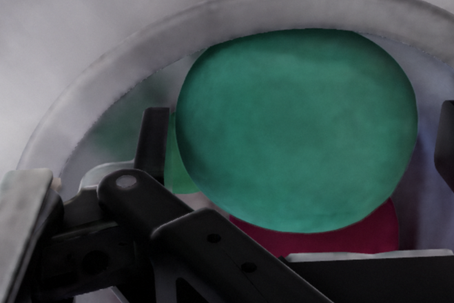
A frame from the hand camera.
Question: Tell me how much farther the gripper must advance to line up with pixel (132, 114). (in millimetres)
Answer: 26mm.

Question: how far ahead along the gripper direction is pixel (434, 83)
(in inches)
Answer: 0.5in.

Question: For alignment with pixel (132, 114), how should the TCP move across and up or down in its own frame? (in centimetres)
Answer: 5.3cm to the left, 1.0cm down.

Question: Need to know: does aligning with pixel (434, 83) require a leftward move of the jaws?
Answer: No.

